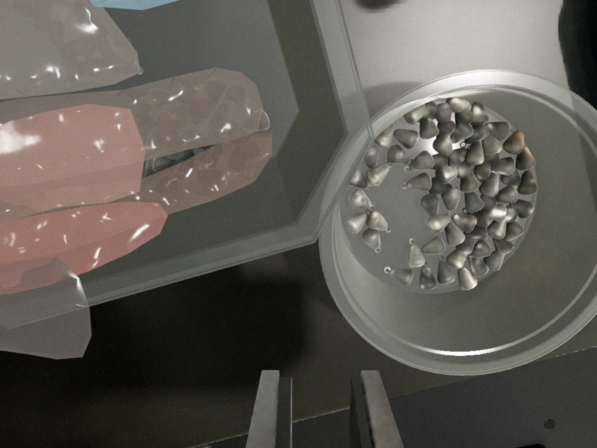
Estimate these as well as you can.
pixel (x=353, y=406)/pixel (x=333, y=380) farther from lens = pixel (x=333, y=380)
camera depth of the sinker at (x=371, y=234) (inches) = 9.9
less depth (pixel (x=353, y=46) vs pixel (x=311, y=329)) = pixel (x=353, y=46)
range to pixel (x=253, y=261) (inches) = 10.5
